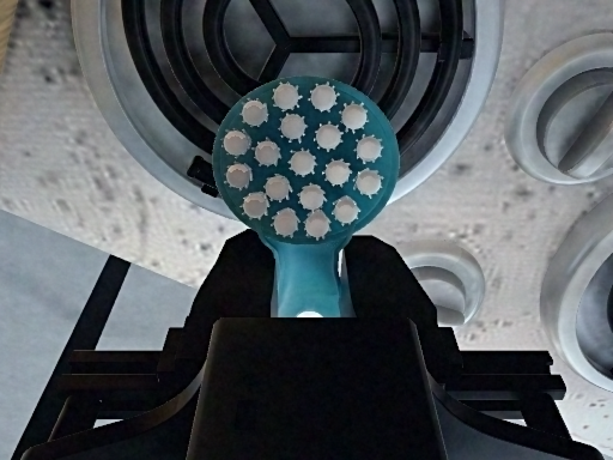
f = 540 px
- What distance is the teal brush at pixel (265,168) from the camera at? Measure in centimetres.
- Roughly 11.9 cm.
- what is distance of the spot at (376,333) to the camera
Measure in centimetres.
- Roughly 7.4 cm.
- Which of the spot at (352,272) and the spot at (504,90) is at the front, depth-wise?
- The spot at (352,272).
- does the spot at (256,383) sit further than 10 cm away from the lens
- No.
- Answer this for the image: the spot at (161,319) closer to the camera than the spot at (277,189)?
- No.
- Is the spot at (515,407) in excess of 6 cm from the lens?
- Yes.
